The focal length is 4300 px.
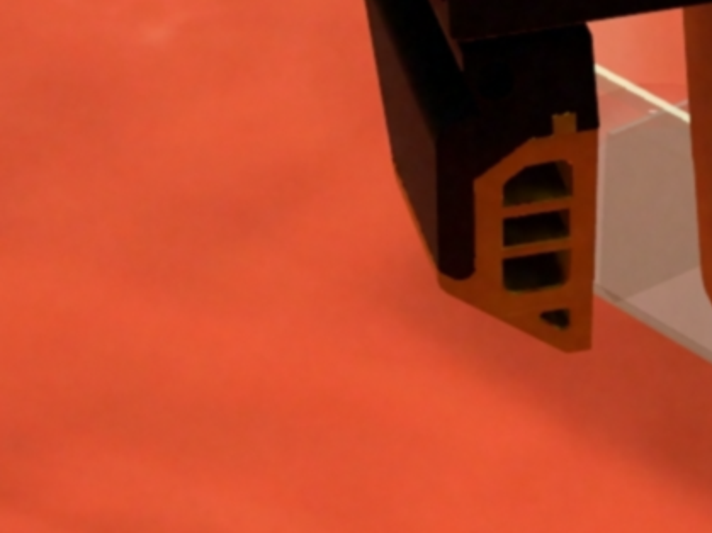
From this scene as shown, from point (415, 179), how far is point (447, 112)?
0.032 meters

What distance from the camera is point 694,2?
2.097 feet

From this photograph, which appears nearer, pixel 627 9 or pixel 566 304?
pixel 627 9

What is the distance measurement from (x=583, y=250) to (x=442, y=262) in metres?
0.023

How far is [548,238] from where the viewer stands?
0.674 m

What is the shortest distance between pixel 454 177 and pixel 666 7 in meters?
0.043

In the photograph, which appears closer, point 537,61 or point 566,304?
point 537,61

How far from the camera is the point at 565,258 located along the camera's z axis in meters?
0.683

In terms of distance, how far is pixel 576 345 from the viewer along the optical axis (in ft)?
2.292

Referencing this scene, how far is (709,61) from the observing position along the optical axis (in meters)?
0.694

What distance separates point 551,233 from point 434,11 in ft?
0.136

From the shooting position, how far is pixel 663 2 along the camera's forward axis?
0.638m

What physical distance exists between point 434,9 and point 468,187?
0.028 m

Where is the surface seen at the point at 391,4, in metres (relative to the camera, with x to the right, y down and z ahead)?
(0.006, -0.041, 0.680)

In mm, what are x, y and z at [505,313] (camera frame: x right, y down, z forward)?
(24, 7, 687)

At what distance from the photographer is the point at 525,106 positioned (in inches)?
25.50

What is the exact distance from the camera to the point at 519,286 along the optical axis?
0.685 metres

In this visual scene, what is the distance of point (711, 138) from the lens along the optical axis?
69.9 cm

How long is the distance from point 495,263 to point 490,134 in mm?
33

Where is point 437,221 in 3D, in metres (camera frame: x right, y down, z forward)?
(0.013, -0.007, 0.663)
